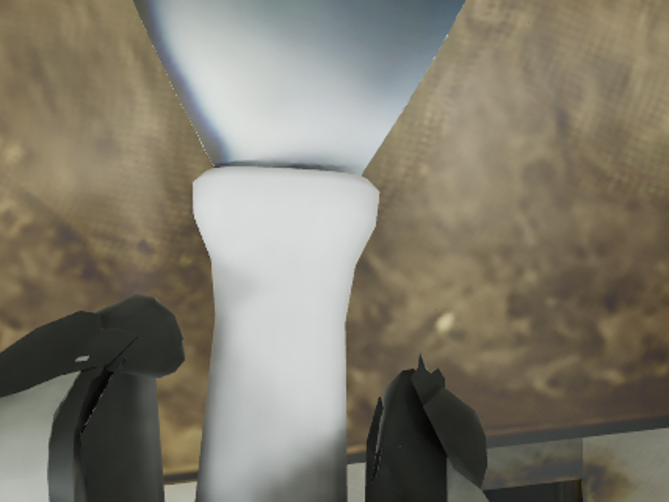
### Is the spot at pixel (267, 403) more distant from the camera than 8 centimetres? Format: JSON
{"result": true}

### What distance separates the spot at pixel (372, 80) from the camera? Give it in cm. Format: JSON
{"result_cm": 13.3}

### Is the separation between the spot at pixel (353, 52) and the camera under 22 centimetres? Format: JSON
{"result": true}

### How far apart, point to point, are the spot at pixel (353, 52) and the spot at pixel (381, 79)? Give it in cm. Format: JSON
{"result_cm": 0.7}

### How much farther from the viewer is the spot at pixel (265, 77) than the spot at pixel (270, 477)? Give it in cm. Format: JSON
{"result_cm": 2.1}

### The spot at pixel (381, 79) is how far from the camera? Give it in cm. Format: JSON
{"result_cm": 13.3}

